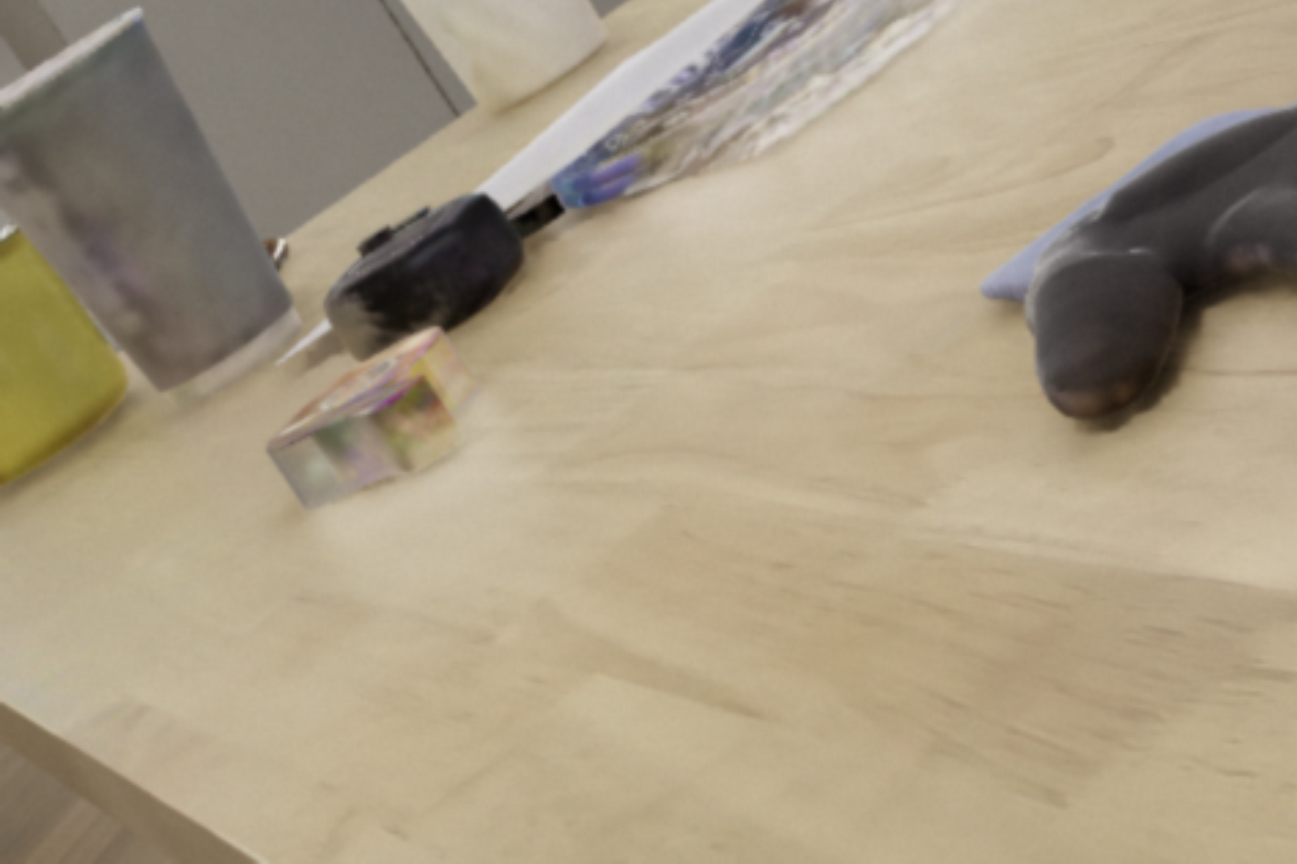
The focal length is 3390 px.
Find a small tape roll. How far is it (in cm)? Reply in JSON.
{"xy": [385, 426], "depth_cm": 94.9}
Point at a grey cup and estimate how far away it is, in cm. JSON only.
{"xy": [64, 171], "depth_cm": 126.4}
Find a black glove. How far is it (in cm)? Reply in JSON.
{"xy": [1251, 174], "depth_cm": 67.6}
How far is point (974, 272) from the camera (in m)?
0.793
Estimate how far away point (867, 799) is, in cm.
52.9
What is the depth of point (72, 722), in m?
0.911
